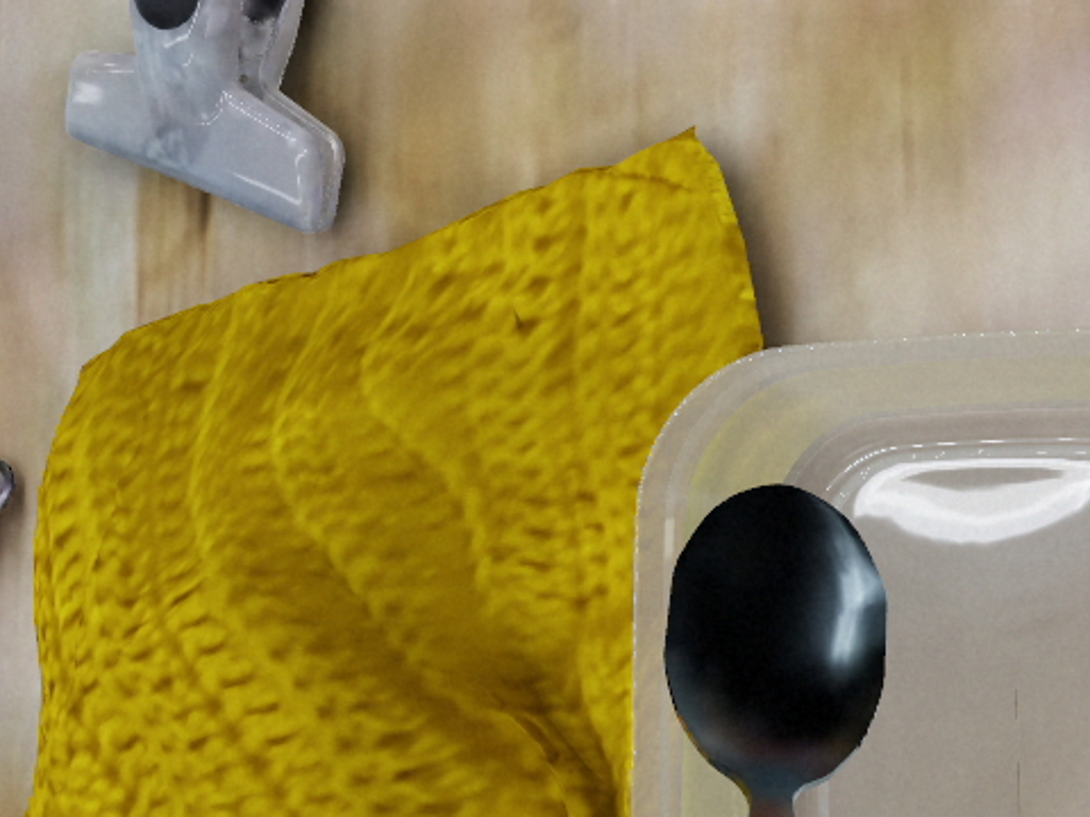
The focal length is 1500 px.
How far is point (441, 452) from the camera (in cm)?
32.1
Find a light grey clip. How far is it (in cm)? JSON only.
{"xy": [228, 91], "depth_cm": 37.2}
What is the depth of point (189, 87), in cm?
37.1
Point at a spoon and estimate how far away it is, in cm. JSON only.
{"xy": [759, 607], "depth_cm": 22.1}
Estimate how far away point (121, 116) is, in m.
0.39
